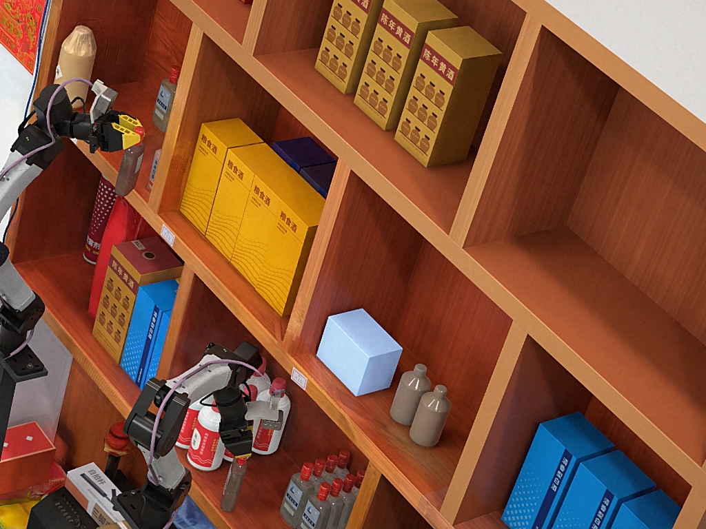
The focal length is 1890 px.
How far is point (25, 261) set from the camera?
4606mm

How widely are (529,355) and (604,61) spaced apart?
565mm

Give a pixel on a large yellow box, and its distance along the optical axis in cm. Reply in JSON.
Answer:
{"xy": [267, 202], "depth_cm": 382.1}

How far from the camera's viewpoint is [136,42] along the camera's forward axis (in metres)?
4.398

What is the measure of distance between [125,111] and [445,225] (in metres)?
1.245

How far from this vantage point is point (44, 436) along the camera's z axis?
16.318 ft

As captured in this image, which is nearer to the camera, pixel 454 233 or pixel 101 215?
pixel 454 233

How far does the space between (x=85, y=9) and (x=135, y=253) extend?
1.841 feet

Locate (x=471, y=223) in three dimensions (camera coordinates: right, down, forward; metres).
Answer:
(0.206, -0.071, 3.274)

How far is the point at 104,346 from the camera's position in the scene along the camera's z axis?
4.411m

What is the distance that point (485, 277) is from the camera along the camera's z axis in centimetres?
326.8

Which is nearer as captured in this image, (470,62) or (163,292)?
(470,62)

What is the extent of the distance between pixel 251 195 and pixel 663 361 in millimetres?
1045

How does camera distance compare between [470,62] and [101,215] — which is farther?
[101,215]

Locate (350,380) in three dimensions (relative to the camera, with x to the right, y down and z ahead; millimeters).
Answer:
(-5, 227, 3698)

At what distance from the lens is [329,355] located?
373.5 cm

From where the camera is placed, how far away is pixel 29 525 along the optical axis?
4738 millimetres

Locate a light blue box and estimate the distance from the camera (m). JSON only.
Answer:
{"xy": [373, 364], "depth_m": 3.663}

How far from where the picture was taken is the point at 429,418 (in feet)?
11.753
